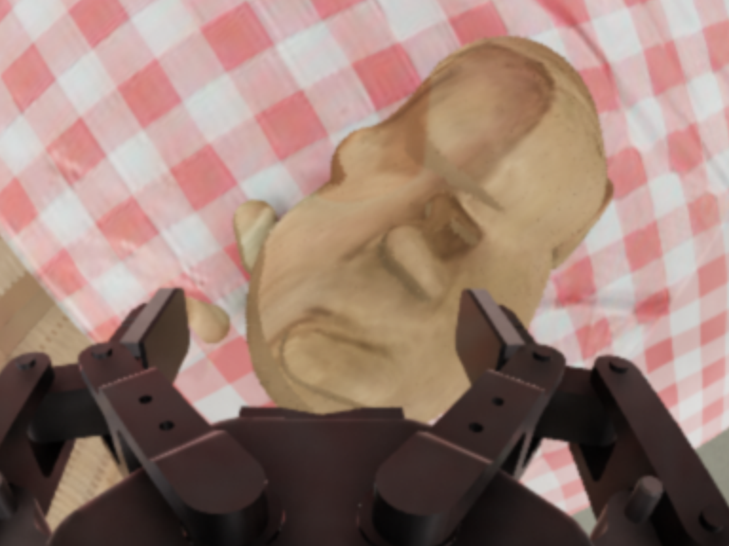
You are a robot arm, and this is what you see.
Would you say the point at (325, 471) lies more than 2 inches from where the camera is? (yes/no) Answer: yes
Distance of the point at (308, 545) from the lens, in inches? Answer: ~2.3 inches
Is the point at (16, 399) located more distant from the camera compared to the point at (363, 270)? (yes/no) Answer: no
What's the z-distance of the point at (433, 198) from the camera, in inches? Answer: ~7.6 inches
